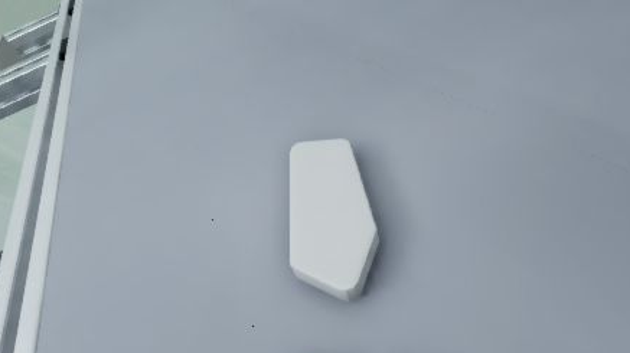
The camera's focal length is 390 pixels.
Q: Would a ruler show the white block at (325, 175) as wider than 0.01 meters?
A: yes
Q: What depth would a depth sensor at the camera report for the white block at (325, 175) (m)? Tell me briefly.
A: 0.157 meters or so.
